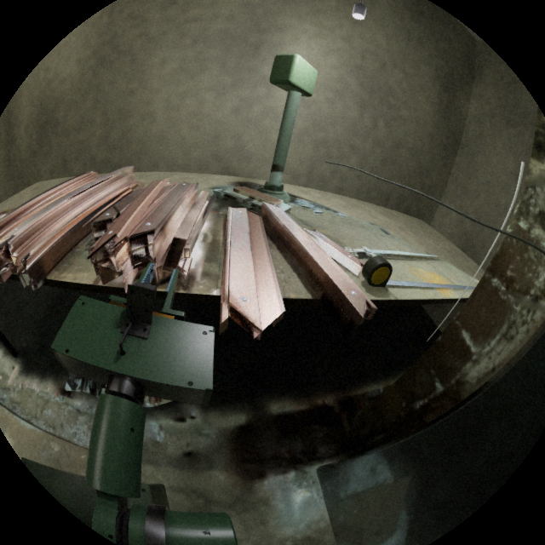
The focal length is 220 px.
**Question:** Distance from camera to the spot at (139,269) minus distance to the spot at (203,374): what is it?
Options: 7.5 centimetres | 3.5 centimetres | 1.6 centimetres | 16.0 centimetres
**Answer:** 16.0 centimetres

**Question:** What's the range from the camera to the long copper profile at (343,301)?
Options: 30.6 centimetres | 18.4 centimetres
**Answer:** 30.6 centimetres

**Question:** What depth does the camera see the spot at (76,353) at?
Options: 11.9 centimetres | 7.4 centimetres | 4.6 centimetres
**Answer:** 11.9 centimetres

**Question:** How far is the long copper profile at (343,301) located from the tape measure at (375,270)?
Options: 3.2 centimetres | 14.5 centimetres | 6.8 centimetres
**Answer:** 14.5 centimetres

